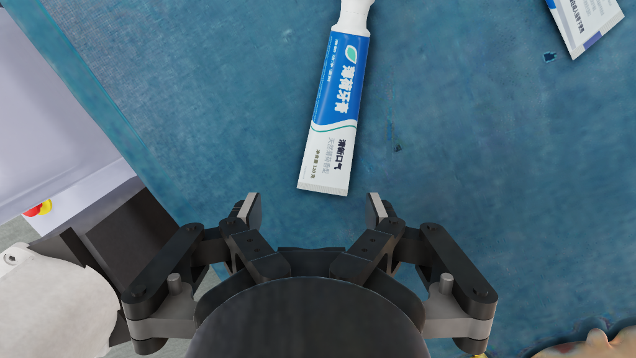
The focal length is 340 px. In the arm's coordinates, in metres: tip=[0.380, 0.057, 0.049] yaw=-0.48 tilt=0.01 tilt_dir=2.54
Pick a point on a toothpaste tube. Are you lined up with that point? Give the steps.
Toothpaste tube: at (331, 161)
Spot straight below the gripper: (316, 146)
Error right in the picture ≈ 0.016 m
Error up in the picture ≈ -0.018 m
Picture right, in the arm's axes = (cos(yaw), sin(yaw)) = (cos(-0.48), sin(-0.48)) = (0.887, -0.462)
Picture up, in the arm's axes = (-sin(yaw), cos(yaw)) = (0.462, 0.887)
Move = error right × picture right + error up × picture up = 0.016 × (0.887, -0.462) + (-0.018) × (0.462, 0.887) = (0.006, -0.023) m
Target = tip + move = (0.380, 0.057) + (0.006, -0.023) = (0.386, 0.034) m
Length of the move = √(0.006² + (-0.023)²) = 0.024 m
Lined up (within 0.02 m)? 0.024 ≥ 0.02, so no
